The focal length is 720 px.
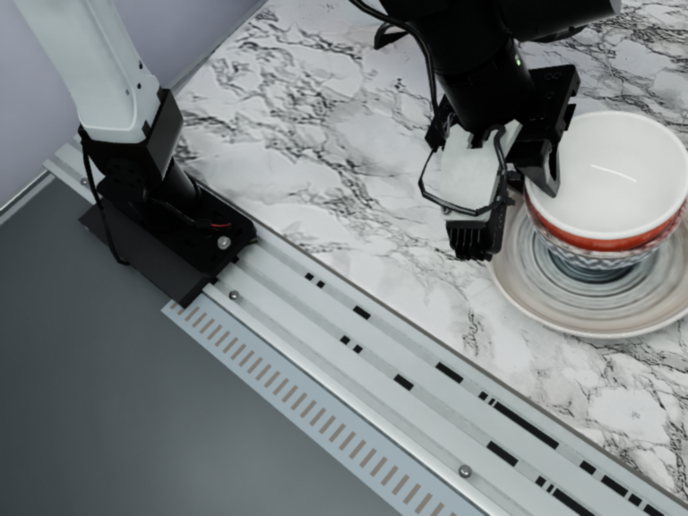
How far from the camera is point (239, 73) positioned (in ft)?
2.84

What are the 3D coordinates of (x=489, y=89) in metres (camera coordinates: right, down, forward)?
(0.097, -0.112, 0.476)

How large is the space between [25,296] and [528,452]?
0.53 meters

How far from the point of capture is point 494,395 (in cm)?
58.4

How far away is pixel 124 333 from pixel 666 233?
0.49 meters

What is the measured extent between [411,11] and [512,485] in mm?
350

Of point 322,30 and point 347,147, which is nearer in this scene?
point 347,147

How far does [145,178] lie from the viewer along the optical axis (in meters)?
0.64

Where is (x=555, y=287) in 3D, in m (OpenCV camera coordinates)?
(0.180, 0.025, 0.609)

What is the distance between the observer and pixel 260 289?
69.1cm

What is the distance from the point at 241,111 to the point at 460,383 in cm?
41.5

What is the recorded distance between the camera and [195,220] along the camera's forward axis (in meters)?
0.73

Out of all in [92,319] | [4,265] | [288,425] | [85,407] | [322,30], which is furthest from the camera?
[322,30]

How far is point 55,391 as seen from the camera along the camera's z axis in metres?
0.69

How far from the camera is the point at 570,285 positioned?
607mm

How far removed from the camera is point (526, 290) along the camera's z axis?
61.1cm

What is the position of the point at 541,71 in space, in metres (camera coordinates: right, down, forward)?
(0.142, -0.134, 0.516)

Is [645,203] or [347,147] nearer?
[645,203]

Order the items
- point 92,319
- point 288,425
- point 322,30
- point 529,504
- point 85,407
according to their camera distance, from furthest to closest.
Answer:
point 322,30 → point 92,319 → point 85,407 → point 288,425 → point 529,504

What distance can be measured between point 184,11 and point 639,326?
26.16 inches

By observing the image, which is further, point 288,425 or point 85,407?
point 85,407

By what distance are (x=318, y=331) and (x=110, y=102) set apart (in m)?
0.26

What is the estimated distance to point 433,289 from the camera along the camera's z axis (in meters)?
0.65
